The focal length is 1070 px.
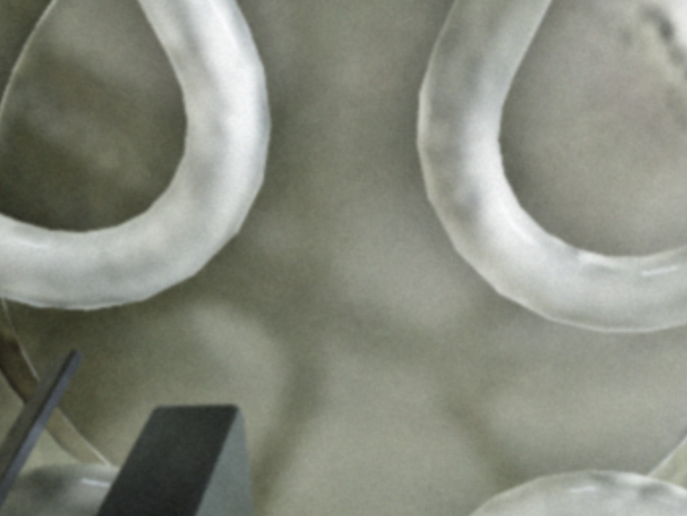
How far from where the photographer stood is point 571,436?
12.9cm

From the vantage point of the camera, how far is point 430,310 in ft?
0.401

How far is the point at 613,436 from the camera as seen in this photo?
0.129 metres

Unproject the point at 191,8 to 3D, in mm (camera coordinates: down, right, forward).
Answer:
(-19, -11, 84)

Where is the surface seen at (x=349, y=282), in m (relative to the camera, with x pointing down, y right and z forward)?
(0.003, 0.001, 0.121)

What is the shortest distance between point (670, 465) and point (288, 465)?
0.214ft

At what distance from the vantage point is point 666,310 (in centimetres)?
8.9

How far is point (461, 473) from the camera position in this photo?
13.2cm

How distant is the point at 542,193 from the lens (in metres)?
0.116

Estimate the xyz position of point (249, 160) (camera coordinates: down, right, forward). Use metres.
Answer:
(-0.008, -0.007, 0.089)

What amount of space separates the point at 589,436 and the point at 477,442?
0.046ft

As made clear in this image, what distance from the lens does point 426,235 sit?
0.389 ft

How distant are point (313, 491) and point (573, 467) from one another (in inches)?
1.30

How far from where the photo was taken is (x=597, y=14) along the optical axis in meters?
0.109

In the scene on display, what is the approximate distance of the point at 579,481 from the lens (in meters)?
0.100
